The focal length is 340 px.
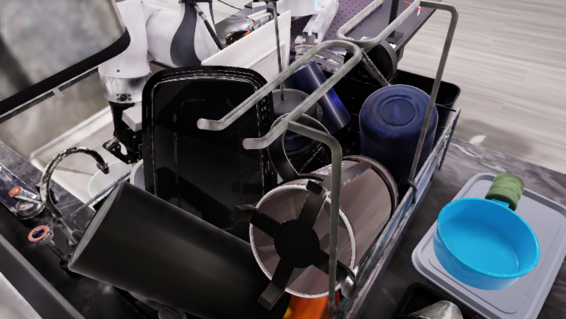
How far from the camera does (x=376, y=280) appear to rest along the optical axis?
438mm

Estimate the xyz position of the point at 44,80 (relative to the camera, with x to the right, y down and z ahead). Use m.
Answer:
(-0.160, -0.053, 0.229)

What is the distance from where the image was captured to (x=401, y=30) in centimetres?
106.8

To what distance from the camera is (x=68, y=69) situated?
239mm

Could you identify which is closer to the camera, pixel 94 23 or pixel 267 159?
pixel 94 23

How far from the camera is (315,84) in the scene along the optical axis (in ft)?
1.634

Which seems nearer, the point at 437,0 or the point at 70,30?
the point at 70,30

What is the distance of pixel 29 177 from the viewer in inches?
25.22

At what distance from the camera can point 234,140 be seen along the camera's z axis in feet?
1.187

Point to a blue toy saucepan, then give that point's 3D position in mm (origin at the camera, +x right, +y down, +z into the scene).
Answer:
[481,249], at (276, 125, 474)

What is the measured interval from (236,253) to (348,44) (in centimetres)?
19.2

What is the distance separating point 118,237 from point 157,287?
0.051 metres

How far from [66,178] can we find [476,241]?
88.6 centimetres

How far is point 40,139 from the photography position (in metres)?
0.878

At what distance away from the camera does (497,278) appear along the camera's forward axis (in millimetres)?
399

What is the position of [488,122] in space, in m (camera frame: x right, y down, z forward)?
(1.193, -0.212, 1.981)

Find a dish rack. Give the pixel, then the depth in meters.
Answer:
(393, 238), 0.334 meters

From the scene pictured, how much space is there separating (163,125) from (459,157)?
510 mm

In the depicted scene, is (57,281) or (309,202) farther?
(57,281)
